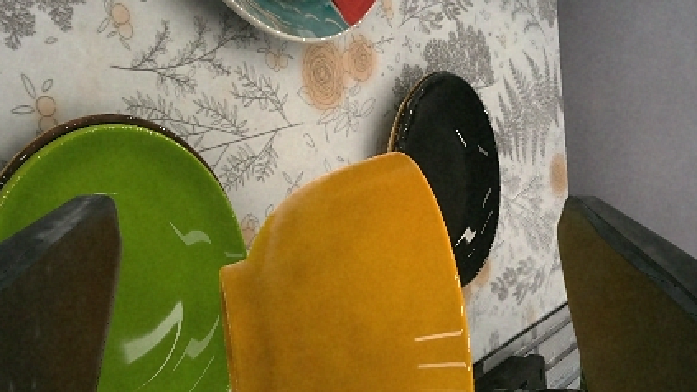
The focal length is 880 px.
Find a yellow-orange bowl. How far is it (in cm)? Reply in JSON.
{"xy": [299, 345], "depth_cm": 23.4}
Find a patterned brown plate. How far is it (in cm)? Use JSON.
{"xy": [20, 157], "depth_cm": 34.3}
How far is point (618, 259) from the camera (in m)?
0.119
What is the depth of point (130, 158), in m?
0.394
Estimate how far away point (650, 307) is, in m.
0.108
